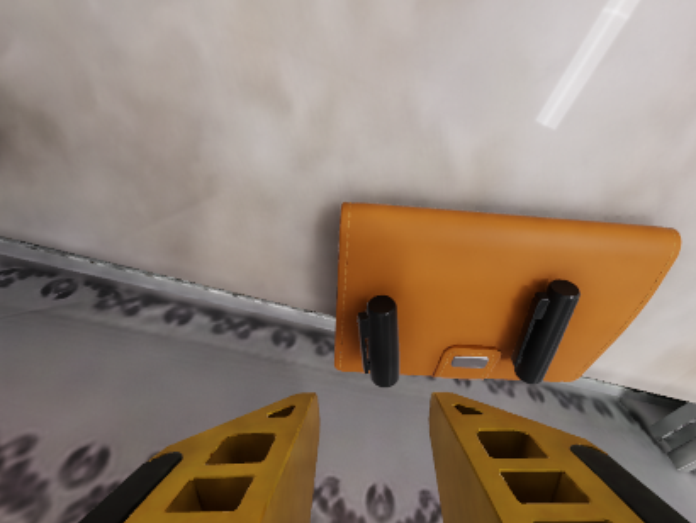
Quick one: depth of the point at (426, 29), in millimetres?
80
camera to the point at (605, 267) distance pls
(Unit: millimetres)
100
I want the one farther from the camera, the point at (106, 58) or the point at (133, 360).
point at (133, 360)
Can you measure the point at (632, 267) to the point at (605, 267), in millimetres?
9
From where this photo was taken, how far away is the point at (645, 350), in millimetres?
142
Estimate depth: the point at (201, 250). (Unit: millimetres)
122
